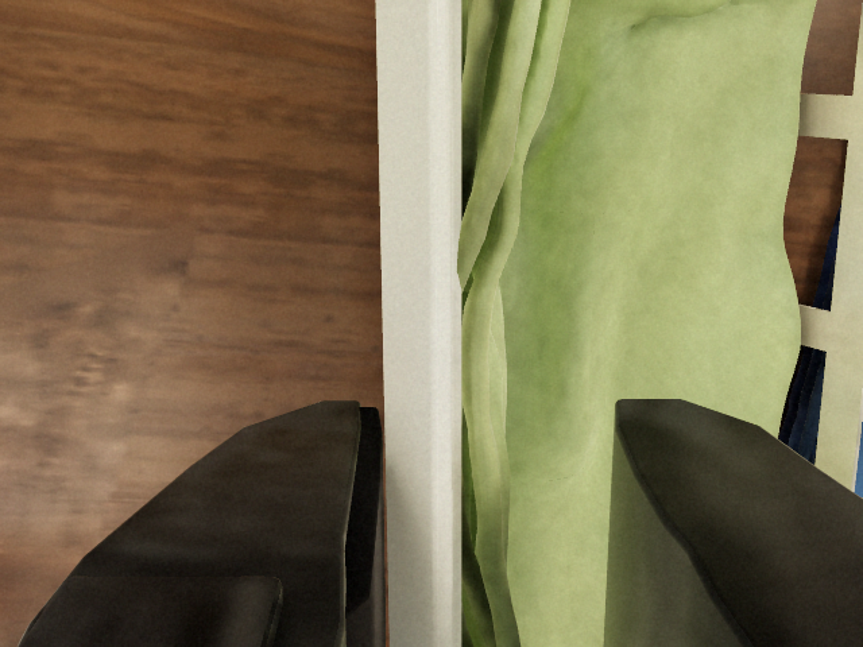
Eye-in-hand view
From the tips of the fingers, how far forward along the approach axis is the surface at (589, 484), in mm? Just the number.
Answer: 47
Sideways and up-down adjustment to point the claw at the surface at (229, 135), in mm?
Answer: 35 to the left, then 28 up
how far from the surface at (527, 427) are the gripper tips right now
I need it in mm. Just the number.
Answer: 41
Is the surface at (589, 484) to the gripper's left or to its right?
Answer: right
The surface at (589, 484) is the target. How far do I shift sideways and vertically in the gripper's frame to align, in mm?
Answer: 17 to the right, then 19 down
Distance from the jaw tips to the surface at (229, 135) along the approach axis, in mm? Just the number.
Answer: 64
